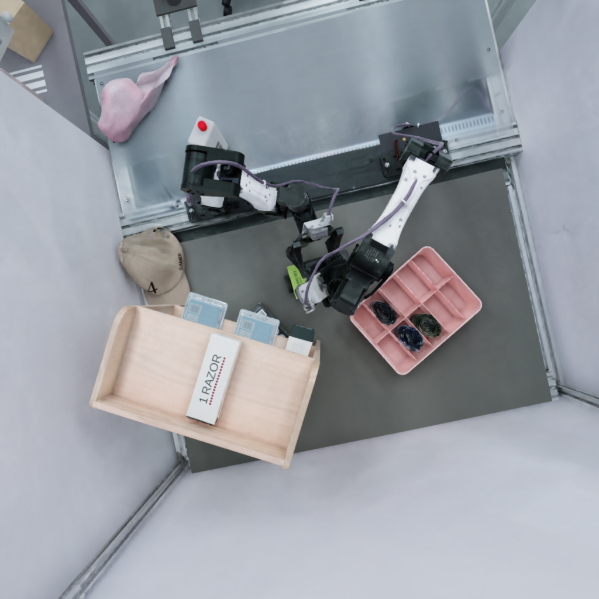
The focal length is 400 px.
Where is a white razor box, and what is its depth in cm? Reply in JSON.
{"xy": [214, 388], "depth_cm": 76.7}
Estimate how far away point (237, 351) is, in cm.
77.1
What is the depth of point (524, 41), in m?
1.080
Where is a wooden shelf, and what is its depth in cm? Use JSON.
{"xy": [162, 377], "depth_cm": 80.8}
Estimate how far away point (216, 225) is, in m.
1.253
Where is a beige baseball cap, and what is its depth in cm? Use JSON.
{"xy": [165, 255], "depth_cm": 119.2}
